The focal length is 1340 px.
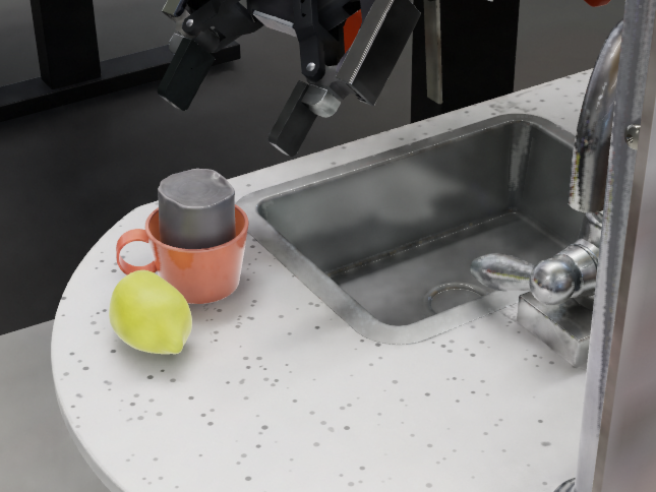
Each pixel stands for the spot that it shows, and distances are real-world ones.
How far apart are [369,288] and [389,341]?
0.165 meters

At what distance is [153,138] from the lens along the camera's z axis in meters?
2.093

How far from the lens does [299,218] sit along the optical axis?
87.3 centimetres

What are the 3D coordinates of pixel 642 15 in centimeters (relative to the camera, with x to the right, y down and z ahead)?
(11.4, -8.4, 48.5)

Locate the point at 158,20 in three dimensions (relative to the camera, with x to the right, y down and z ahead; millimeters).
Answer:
(-312, -414, 2472)

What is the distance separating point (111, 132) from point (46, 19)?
7.82 inches

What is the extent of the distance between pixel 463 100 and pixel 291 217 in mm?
398

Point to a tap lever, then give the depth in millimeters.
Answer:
(568, 269), 698 millimeters

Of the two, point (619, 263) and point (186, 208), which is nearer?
point (619, 263)

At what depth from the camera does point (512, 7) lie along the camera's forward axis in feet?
3.938

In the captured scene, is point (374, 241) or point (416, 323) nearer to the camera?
point (416, 323)

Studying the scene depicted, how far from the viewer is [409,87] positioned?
2.246 m

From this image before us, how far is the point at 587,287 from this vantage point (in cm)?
70.5

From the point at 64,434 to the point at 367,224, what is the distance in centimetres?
72.1

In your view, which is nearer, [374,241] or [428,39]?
[374,241]

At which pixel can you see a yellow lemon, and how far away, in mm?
(152,314), 697 mm

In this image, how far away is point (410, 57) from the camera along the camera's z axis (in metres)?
2.346

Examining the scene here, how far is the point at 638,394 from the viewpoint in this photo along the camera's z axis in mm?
538

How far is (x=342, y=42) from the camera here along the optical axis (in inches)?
28.99
